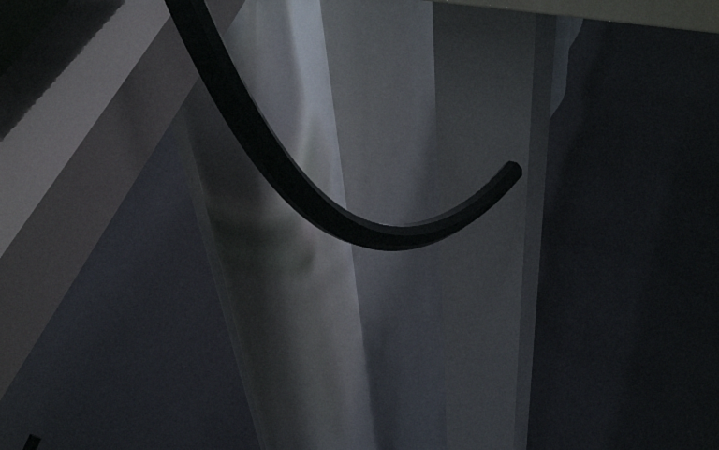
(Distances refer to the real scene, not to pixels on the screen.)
The vector from the spot at [375, 229] to the spot at [16, 307] has a length of 9.8 cm.
The spot at [481, 191] and the spot at [160, 114] are 12.7 cm apart.
The spot at [481, 191] is at a depth of 30.1 cm.
